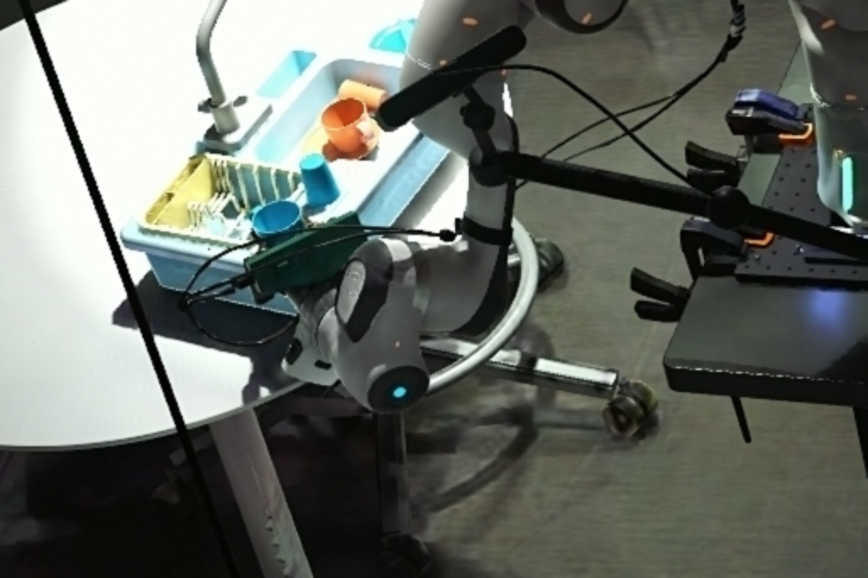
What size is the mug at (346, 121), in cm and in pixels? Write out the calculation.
Real size ≈ 6.6 cm
Edges: (336, 101), (360, 148)
Size in pixels = √((360 - 336)² + (148 - 101)²) = 53 px
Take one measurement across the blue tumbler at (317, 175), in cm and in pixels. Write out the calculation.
Real size ≈ 6.2 cm
Edges: (312, 154), (325, 206)
Size in pixels = √((325 - 312)² + (206 - 154)²) = 54 px
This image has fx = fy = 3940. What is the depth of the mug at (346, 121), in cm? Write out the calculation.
Depth = focal length · real size / size in pixels = 3940 · 6.6 / 53 = 490.6 cm
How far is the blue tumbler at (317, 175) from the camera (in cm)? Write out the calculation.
Depth = focal length · real size / size in pixels = 3940 · 6.2 / 54 = 452.4 cm
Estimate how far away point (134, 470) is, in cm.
606.7
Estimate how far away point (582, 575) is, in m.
5.645
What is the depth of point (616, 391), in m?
5.926
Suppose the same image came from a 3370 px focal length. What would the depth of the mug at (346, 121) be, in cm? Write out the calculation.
Depth = focal length · real size / size in pixels = 3370 · 6.6 / 53 = 419.7 cm
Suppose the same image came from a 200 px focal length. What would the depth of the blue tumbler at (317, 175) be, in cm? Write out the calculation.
Depth = focal length · real size / size in pixels = 200 · 6.2 / 54 = 23.0 cm
